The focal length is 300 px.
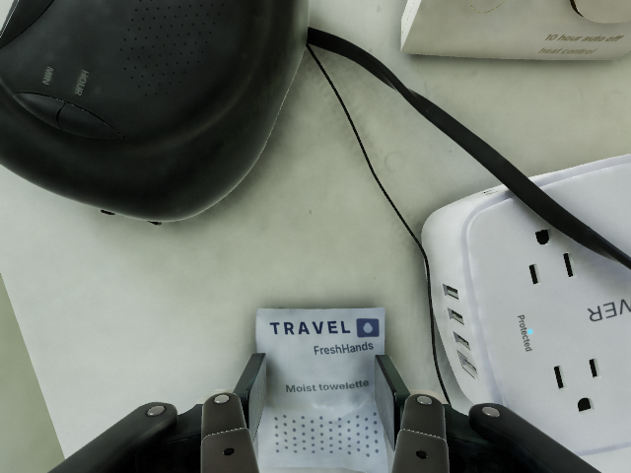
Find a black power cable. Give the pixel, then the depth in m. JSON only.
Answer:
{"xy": [499, 163], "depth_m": 0.103}

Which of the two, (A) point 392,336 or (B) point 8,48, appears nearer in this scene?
(B) point 8,48

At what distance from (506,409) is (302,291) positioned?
3.50 inches

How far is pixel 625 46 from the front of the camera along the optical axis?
136 millimetres

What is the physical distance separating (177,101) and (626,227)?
15.7 cm

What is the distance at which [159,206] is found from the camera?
0.357 ft

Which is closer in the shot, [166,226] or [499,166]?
[499,166]

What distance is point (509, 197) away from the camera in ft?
0.351

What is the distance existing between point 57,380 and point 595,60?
30.3 cm

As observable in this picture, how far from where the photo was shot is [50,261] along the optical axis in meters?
0.146

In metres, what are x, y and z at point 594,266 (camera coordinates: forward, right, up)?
(0.107, 0.097, -0.011)

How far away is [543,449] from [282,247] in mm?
113

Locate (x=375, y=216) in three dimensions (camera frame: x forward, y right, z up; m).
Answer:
(0.147, 0.029, 0.010)

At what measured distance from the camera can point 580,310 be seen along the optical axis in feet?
0.351

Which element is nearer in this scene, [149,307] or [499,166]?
[499,166]

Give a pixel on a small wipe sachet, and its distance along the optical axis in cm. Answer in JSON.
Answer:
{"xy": [313, 361], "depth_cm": 13.9}

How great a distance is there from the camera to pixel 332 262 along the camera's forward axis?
5.82 inches

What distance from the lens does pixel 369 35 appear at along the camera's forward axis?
0.145 m

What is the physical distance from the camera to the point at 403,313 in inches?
5.86
